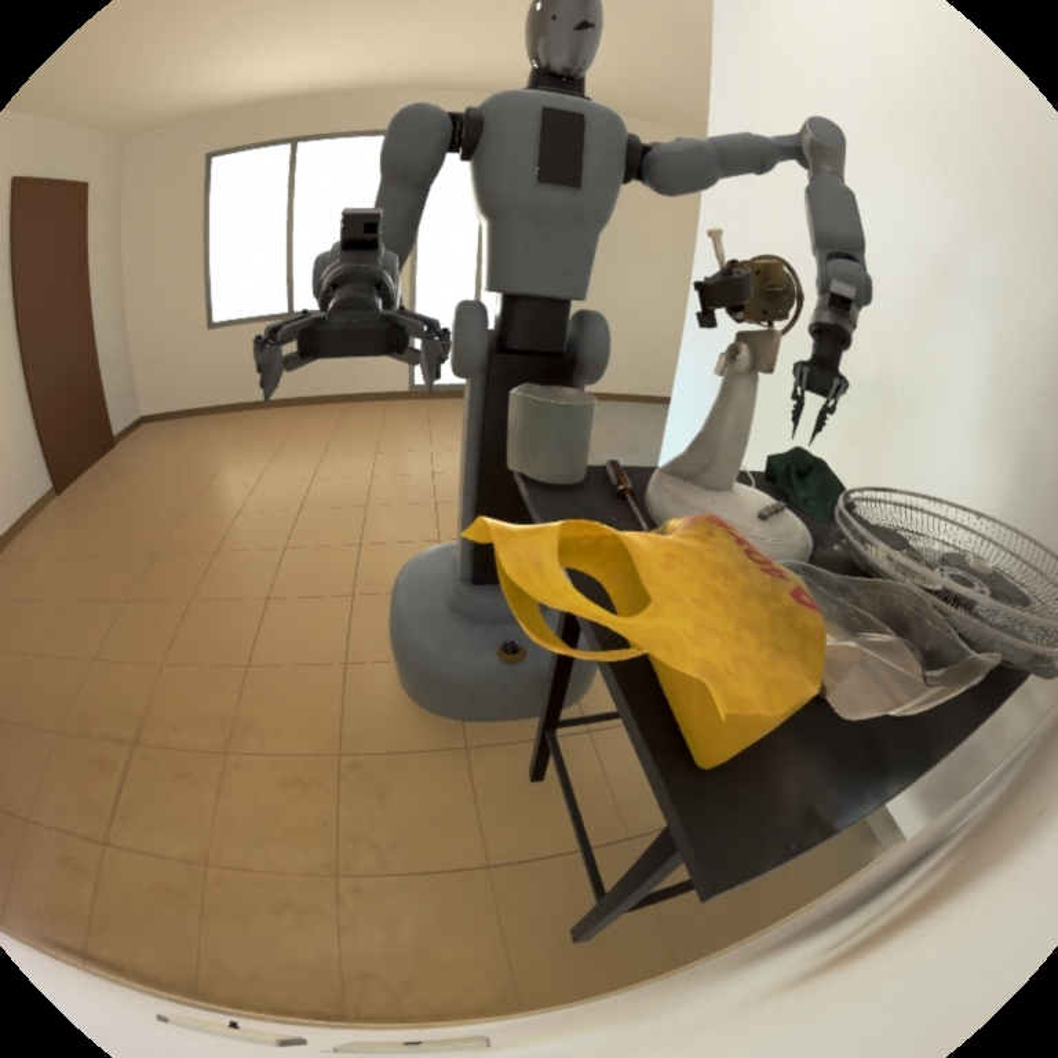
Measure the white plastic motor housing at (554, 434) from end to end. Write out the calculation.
Real span ≈ 11.0 cm
Edge pixels: (508, 428), (590, 439)
Span in the image = √((590 − 508)² + (439 − 428)²) = 83 px
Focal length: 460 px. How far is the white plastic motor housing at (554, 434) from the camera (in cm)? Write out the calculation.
Distance = focal length × real span ÷ span in the image = 460 × 11.0 ÷ 83 = 61.0 cm
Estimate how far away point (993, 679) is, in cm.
32.3
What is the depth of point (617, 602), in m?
0.237
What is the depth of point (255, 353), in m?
0.277
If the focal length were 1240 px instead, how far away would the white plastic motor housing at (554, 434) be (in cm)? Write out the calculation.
Distance = focal length × real span ÷ span in the image = 1240 × 11.0 ÷ 83 = 164.3 cm
